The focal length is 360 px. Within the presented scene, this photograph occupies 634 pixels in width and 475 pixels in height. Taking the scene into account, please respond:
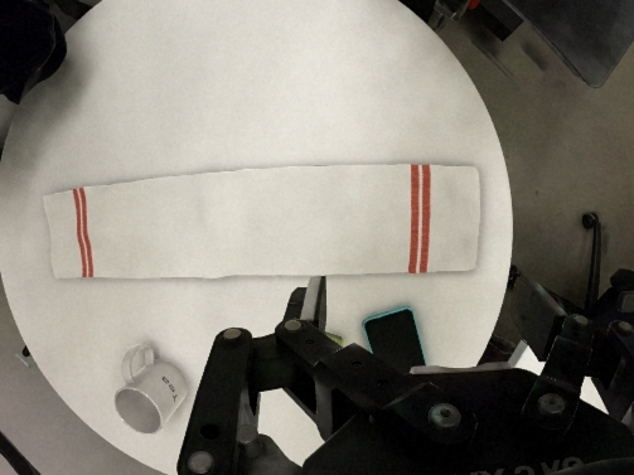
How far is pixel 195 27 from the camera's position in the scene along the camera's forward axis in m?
0.446

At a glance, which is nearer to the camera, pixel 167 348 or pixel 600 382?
pixel 600 382

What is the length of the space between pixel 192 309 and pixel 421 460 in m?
0.484

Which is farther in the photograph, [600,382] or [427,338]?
[427,338]

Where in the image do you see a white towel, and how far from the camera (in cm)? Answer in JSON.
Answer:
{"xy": [270, 218], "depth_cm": 46.7}

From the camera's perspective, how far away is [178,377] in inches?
19.52

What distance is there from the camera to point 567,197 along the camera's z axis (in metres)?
1.116

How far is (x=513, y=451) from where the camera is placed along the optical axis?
2.39 inches

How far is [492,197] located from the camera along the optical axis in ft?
1.447

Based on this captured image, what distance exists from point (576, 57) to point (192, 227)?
1.722 ft

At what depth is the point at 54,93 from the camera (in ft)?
1.566

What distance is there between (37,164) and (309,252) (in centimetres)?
50.4

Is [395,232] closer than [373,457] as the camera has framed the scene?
No

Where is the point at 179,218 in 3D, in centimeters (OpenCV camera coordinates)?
(-19.0, -2.8, 47.9)

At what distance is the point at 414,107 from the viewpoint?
43.6 cm

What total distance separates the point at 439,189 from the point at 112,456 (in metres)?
0.997

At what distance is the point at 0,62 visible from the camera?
284 mm

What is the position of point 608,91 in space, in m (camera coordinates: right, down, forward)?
(1.149, -0.610, 1.039)

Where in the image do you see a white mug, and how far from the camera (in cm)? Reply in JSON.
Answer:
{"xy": [146, 401], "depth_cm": 49.5}
